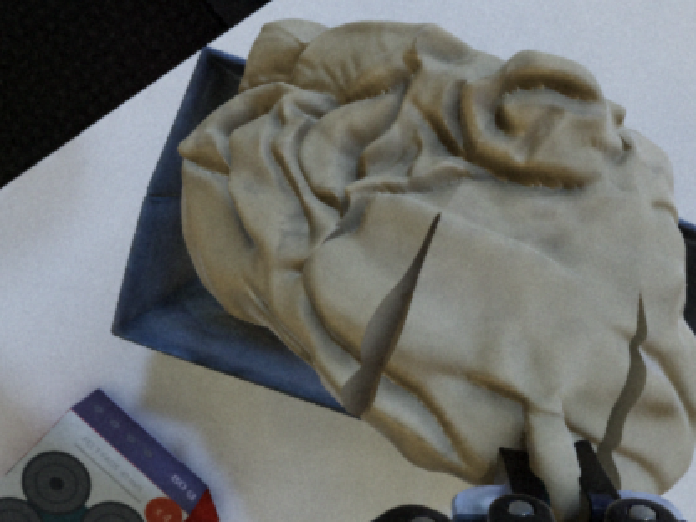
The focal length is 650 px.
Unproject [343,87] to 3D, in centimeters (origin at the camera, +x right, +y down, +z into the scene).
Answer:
(-0.1, -5.1, 20.2)

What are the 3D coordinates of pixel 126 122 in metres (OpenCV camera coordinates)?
(-0.144, -0.089, 0.451)

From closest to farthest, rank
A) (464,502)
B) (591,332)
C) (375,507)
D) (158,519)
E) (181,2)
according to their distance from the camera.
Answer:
1. (464,502)
2. (591,332)
3. (158,519)
4. (375,507)
5. (181,2)

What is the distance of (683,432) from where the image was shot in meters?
0.17

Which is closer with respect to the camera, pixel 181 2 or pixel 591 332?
pixel 591 332

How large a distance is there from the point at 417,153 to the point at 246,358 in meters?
0.20

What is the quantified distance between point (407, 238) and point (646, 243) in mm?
67

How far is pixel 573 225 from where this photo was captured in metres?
0.17

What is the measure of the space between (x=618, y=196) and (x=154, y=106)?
34.9 cm

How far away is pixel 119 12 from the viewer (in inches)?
48.63

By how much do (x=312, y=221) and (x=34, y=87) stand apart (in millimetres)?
1261

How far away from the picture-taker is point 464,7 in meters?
0.42

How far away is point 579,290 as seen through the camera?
0.513 ft

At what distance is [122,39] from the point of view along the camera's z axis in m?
1.24

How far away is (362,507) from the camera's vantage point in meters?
0.47

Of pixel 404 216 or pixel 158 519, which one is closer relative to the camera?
pixel 404 216

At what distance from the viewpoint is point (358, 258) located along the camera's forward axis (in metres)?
0.17
